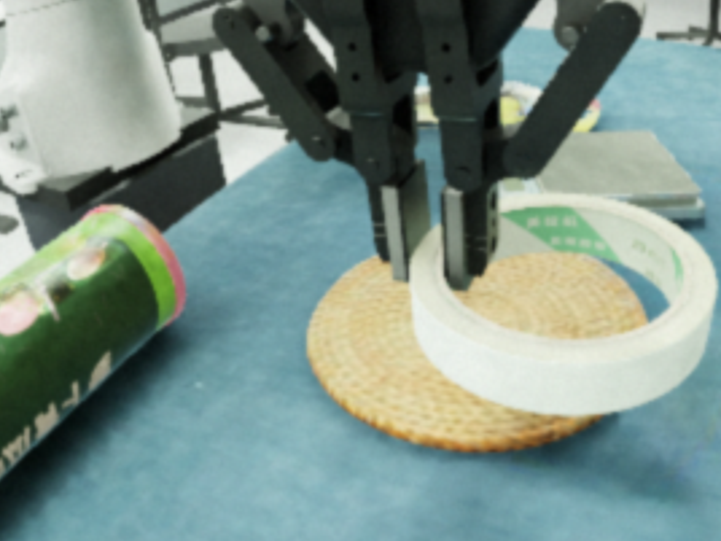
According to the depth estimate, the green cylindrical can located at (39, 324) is 262 mm from the camera.
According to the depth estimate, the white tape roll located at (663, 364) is 177 mm from the camera.
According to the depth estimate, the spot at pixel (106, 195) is 516 mm from the camera.
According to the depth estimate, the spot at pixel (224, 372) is 313 mm from the camera.
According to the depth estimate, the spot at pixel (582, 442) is 254 mm from the camera.
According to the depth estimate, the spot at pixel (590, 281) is 332 mm from the camera.
